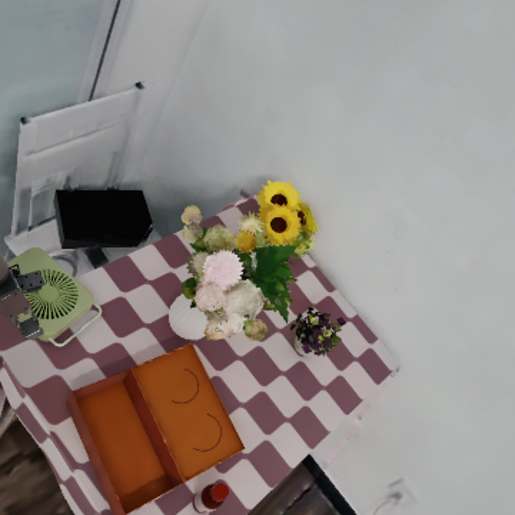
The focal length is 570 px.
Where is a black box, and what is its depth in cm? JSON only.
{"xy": [85, 228], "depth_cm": 161.2}
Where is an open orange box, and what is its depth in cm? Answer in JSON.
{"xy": [128, 442], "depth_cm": 112.4}
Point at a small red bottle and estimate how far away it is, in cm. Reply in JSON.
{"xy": [198, 502], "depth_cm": 109.5}
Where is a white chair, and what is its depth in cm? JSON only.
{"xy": [46, 236], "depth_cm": 161.5}
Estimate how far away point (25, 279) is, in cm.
90.1
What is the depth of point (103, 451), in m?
1.095
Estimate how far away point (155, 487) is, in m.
1.107
